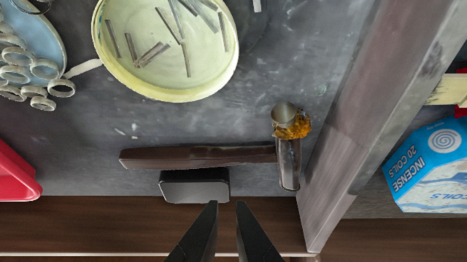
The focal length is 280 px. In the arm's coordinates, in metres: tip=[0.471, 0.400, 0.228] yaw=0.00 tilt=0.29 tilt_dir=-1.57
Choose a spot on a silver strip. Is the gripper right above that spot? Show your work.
Silver strip: at (188, 71)
Going straight down, the gripper lands at: (229, 49)
Offset right in the image ≈ -0.035 m
Offset up in the image ≈ -0.022 m
Image right, in the arm's axes = (cos(yaw), sin(yaw)) = (cos(0.00), sin(0.00)) = (1.000, 0.000)
Image up, in the arm's axes = (-sin(yaw), cos(yaw)) = (0.000, 1.000)
Move = offset right * image right + offset up * image up = -0.035 * (1.000, 0.000) + (-0.022) * (0.000, 1.000) = (-0.035, -0.022) m
New position = tip + move = (0.471, 0.400) + (-0.035, -0.022) = (0.436, 0.378) m
Distance to move = sqrt((-0.035)^2 + (-0.022)^2) = 0.041 m
Lined up (within 0.02 m)? 0.041 >= 0.02, so no
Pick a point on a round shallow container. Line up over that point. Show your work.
Round shallow container: at (174, 85)
Going straight down, the gripper lands at: (229, 49)
Offset right in the image ≈ -0.051 m
Offset up in the image ≈ -0.039 m
Image right, in the arm's axes = (cos(yaw), sin(yaw)) = (cos(0.00), sin(0.00)) = (1.000, 0.000)
Image up, in the arm's axes = (-sin(yaw), cos(yaw)) = (0.000, 1.000)
Move = offset right * image right + offset up * image up = -0.051 * (1.000, 0.000) + (-0.039) * (0.000, 1.000) = (-0.051, -0.039) m
New position = tip + move = (0.471, 0.400) + (-0.051, -0.039) = (0.420, 0.361) m
Distance to move = sqrt((-0.051)^2 + (-0.039)^2) = 0.064 m
Already lined up (within 0.02 m)? 0.064 >= 0.02, so no
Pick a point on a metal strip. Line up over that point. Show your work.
Metal strip: at (141, 58)
Going straight down, the gripper lands at: (229, 49)
Offset right in the image ≈ -0.073 m
Offset up in the image ≈ -0.008 m
Image right, in the arm's axes = (cos(yaw), sin(yaw)) = (cos(0.00), sin(0.00)) = (1.000, 0.000)
Image up, in the arm's axes = (-sin(yaw), cos(yaw)) = (0.000, 1.000)
Move = offset right * image right + offset up * image up = -0.073 * (1.000, 0.000) + (-0.008) * (0.000, 1.000) = (-0.073, -0.008) m
New position = tip + move = (0.471, 0.400) + (-0.073, -0.008) = (0.398, 0.392) m
Distance to move = sqrt((-0.073)^2 + (-0.008)^2) = 0.073 m
Already lined up (within 0.02 m)? 0.073 >= 0.02, so no
